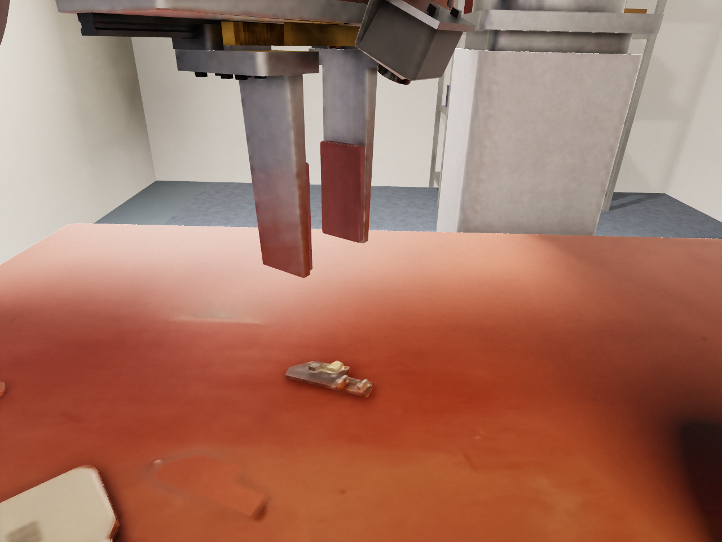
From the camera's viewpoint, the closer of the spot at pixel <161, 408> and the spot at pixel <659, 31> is the spot at pixel <161, 408>.
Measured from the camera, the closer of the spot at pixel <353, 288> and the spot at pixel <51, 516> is the spot at pixel <51, 516>.
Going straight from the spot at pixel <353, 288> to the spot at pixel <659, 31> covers 0.335 m.
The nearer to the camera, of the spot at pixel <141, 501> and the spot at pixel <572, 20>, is the spot at pixel <141, 501>.
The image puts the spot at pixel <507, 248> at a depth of 0.369 m.
